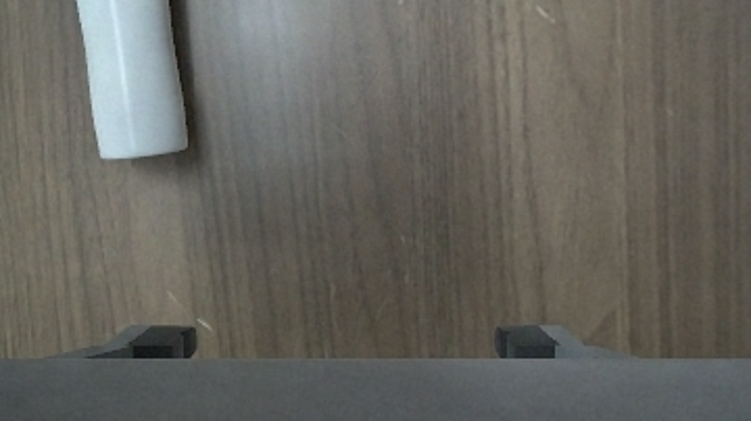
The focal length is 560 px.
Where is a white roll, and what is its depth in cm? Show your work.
Pixel: (134, 1)
Edges: (85, 47), (172, 34)
Size in pixels = √((172 - 85)² + (47 - 34)²) = 88 px
Actual size ≈ 2.9 cm
Depth = focal length · actual size / size in pixels = 560 · 2.9 / 88 = 18.5 cm
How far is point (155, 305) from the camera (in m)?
0.231
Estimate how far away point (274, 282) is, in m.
0.229
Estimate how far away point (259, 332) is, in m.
0.231
